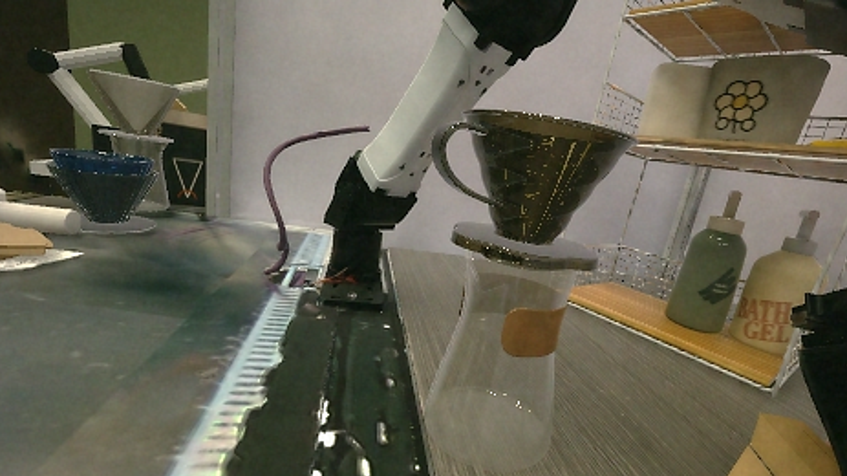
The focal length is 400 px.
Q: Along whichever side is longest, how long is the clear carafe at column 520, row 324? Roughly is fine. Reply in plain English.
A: 13 cm or so.
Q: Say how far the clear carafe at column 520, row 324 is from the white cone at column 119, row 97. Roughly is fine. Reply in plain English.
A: Roughly 74 cm.
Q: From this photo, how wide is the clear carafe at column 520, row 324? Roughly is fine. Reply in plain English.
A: About 7 cm, judging by the image.
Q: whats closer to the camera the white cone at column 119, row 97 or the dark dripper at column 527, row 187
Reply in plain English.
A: That would be the dark dripper.
